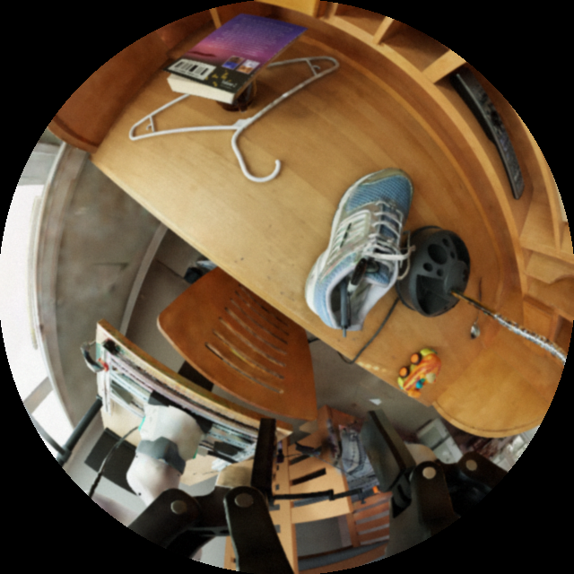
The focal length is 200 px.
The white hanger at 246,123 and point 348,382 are 1.584 m apart.
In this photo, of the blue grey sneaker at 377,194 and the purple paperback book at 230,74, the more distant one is the blue grey sneaker.
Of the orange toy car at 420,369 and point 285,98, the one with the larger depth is the orange toy car at 420,369.
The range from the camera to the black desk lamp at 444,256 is 0.243 m.
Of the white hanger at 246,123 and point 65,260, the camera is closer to the white hanger at 246,123.
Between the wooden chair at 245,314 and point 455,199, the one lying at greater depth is the wooden chair at 245,314.
